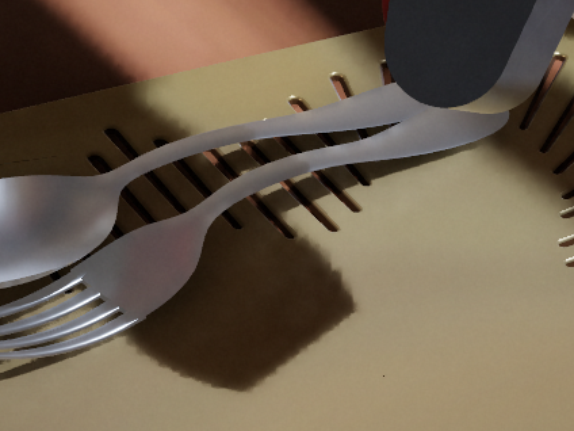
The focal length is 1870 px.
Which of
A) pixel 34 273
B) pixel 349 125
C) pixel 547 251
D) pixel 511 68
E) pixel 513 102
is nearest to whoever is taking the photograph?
pixel 511 68

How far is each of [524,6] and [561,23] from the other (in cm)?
3.1

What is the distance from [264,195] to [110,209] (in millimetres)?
46

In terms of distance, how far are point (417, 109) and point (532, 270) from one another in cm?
7.3

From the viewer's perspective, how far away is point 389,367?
0.412m

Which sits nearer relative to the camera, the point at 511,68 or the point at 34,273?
the point at 511,68

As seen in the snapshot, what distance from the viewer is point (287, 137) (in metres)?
0.491

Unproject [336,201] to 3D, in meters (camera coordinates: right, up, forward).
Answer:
(0.012, 0.004, 0.466)

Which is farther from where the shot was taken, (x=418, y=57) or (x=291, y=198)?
(x=291, y=198)

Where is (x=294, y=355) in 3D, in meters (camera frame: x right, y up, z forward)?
(0.002, -0.031, 0.414)

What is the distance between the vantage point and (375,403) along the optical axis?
40.1cm

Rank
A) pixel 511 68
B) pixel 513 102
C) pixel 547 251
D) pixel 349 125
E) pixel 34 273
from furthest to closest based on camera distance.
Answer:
pixel 349 125
pixel 547 251
pixel 34 273
pixel 513 102
pixel 511 68

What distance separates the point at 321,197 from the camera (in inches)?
18.38

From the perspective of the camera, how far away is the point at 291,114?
1.596 ft

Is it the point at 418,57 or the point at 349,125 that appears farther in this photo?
the point at 349,125

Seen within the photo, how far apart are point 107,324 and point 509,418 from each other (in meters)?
0.091

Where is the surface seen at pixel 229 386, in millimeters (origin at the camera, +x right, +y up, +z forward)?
(-12, -37, 403)

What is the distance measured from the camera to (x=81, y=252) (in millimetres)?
426

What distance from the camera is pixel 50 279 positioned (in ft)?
1.418

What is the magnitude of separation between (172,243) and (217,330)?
26mm

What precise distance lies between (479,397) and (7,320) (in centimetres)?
10.7

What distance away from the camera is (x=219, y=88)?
0.508 meters

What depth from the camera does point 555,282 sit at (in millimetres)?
442
